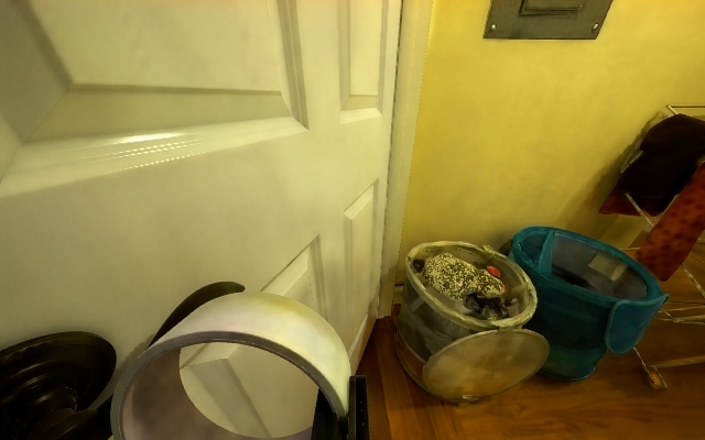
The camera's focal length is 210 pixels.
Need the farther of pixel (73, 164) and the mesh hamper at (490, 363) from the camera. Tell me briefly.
I think the mesh hamper at (490, 363).
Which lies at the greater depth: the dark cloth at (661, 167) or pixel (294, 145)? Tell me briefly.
The dark cloth at (661, 167) is more distant.
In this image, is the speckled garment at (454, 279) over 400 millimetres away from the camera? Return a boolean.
True
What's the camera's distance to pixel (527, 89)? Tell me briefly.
Depth: 749 millimetres.
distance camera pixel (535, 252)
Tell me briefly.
I'd estimate 873 millimetres.
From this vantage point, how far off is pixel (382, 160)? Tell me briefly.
Roughly 661 millimetres from the viewpoint.
